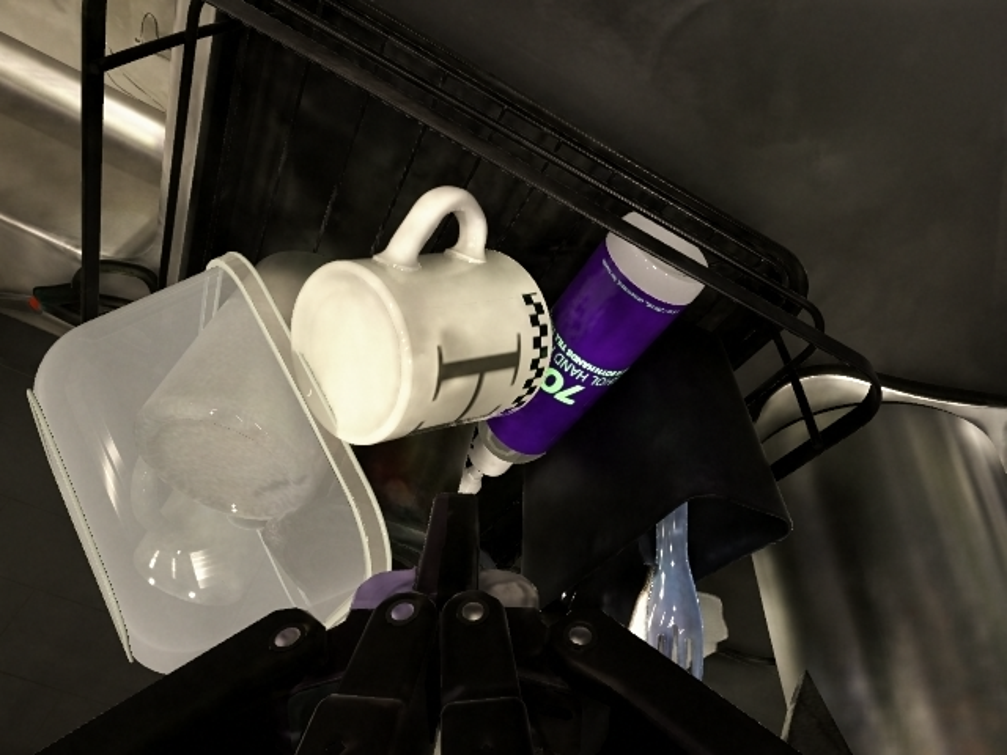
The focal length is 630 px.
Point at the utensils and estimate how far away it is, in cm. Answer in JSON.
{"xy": [674, 571], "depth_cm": 30.2}
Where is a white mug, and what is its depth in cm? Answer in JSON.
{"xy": [392, 321], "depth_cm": 22.6}
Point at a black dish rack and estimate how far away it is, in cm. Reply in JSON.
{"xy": [778, 315], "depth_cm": 22.3}
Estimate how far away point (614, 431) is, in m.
0.305
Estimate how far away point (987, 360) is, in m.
0.365
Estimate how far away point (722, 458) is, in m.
0.255
